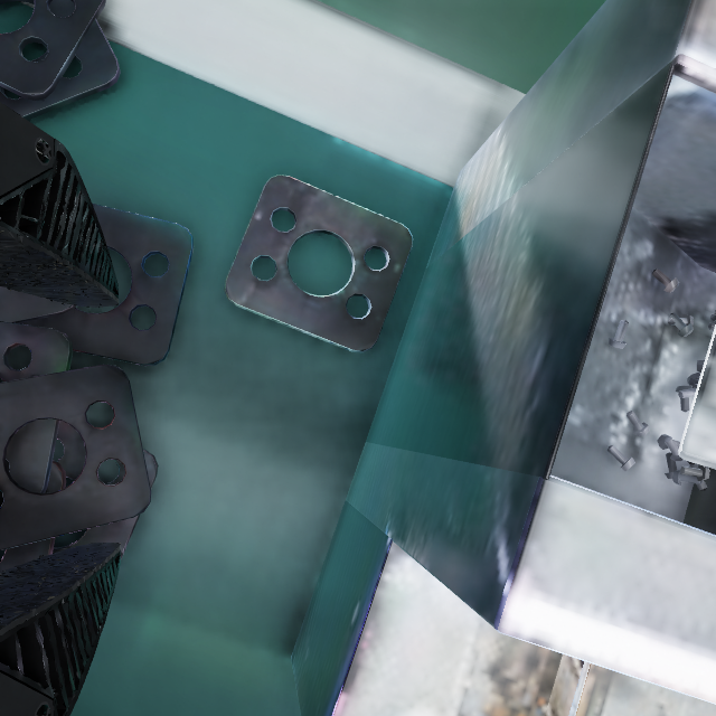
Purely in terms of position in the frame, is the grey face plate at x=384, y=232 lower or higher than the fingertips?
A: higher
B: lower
A
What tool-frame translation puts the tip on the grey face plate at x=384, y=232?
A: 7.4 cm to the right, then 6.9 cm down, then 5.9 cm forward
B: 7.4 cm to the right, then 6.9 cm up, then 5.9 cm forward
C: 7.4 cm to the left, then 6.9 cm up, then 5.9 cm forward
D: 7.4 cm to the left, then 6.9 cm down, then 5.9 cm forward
B
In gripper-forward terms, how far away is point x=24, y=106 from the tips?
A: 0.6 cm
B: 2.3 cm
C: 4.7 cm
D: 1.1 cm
B
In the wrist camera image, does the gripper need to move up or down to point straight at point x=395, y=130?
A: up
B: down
A
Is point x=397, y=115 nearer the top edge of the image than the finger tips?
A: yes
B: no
A
